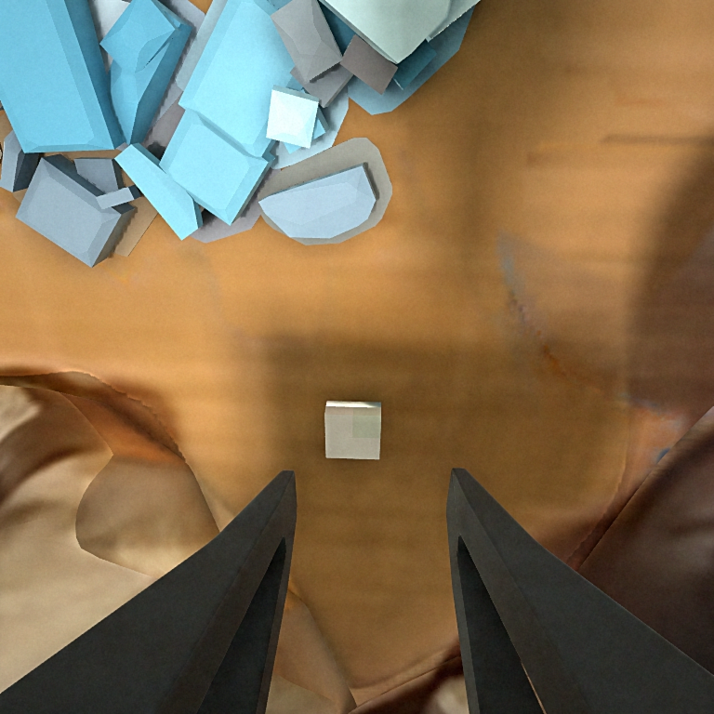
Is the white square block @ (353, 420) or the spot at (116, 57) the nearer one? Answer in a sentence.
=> The white square block @ (353, 420) and the spot at (116, 57) differ in depth, and the closer of them is the spot at (116, 57).
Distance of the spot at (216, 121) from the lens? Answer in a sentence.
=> Looking through the camera, the spot at (216, 121) is about 8.8 cm away.
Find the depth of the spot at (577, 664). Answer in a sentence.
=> The camera is separated from the spot at (577, 664) by 4.9 cm.
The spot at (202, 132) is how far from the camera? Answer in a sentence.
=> The camera is separated from the spot at (202, 132) by 8.9 cm.
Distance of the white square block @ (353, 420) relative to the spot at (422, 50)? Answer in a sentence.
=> Going straight from the spot at (422, 50) to the white square block @ (353, 420) covers 8.4 cm.
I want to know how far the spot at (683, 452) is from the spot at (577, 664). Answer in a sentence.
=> The distance of the spot at (683, 452) from the spot at (577, 664) is about 6.8 cm.
